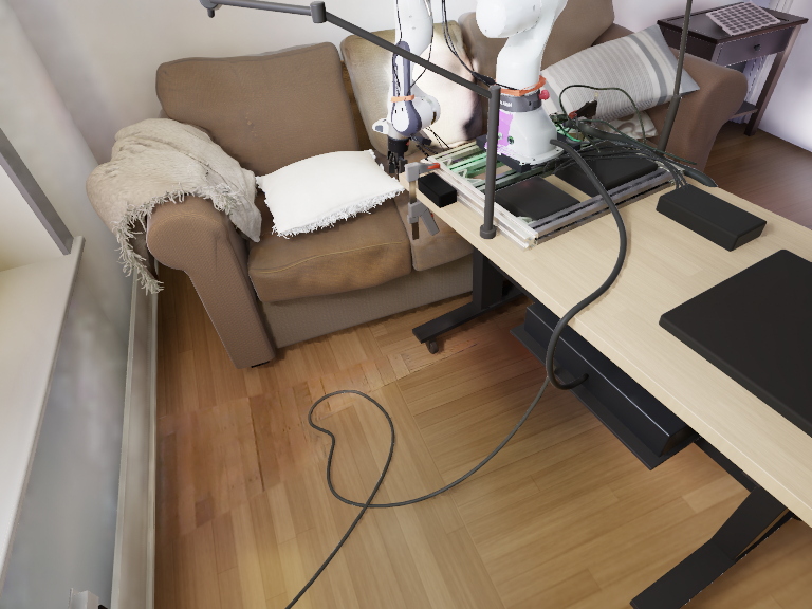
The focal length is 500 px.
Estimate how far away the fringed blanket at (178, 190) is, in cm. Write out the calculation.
Physical span: about 47.8 cm
Endpoints: (106, 227), (236, 161)
Span in the image = sqrt((236 - 106)^2 + (227 - 161)^2) = 146 px
Distance = focal length * physical span / span in the image = 500 * 47.8 / 146 = 163.7 cm
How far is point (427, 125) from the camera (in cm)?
156.3
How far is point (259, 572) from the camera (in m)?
1.368
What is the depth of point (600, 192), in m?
1.174
